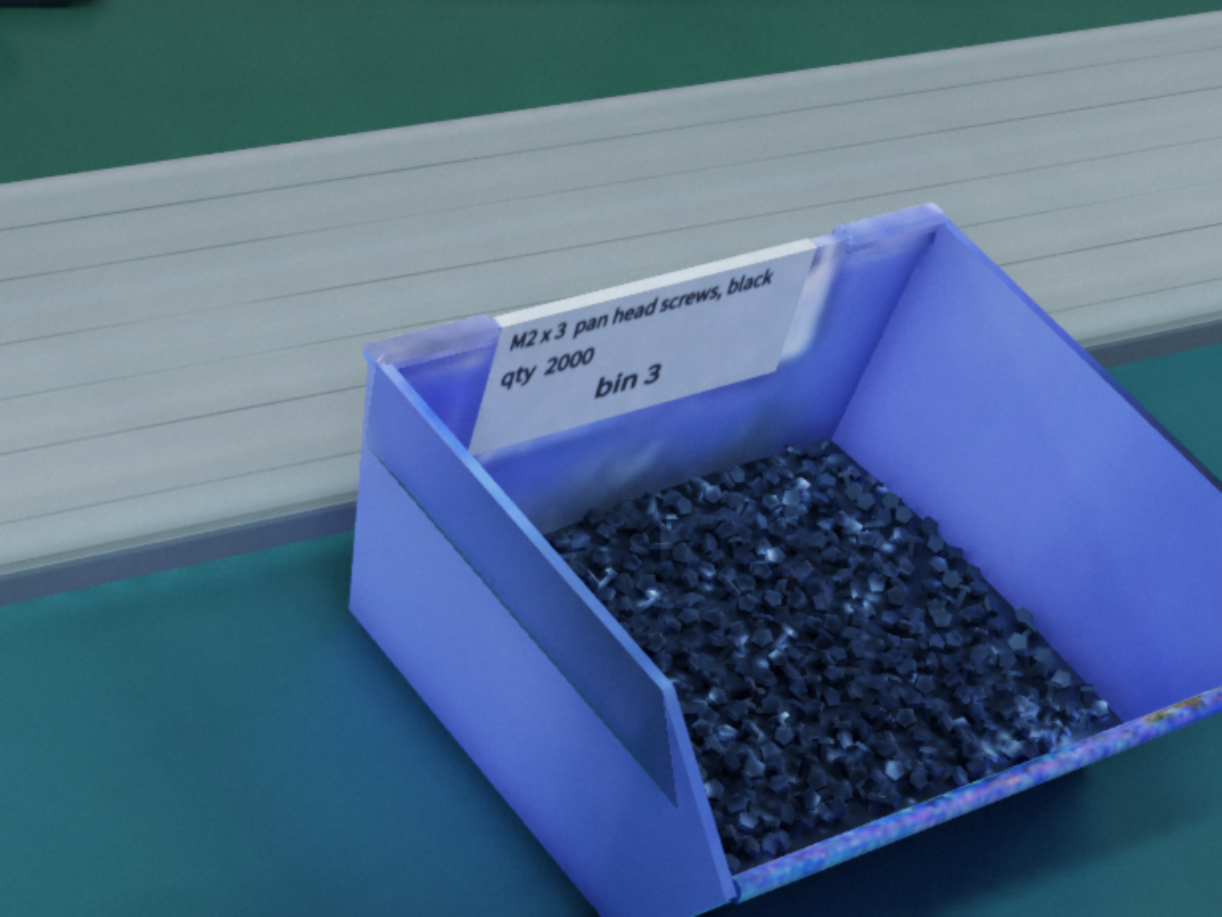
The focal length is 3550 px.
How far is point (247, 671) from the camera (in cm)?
52.1
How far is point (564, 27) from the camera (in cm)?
72.1
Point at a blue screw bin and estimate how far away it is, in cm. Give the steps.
Position in the image: (961, 381)
Edges: (393, 663), (1201, 462)
Size in pixels = √((1201 − 393)² + (663 − 462)²) = 833 px
Physical size ≈ 12.6 cm
Depth = focal length × physical size ÷ size in pixels = 3550 × 12.6 ÷ 833 = 53.7 cm
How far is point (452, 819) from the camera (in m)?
0.510
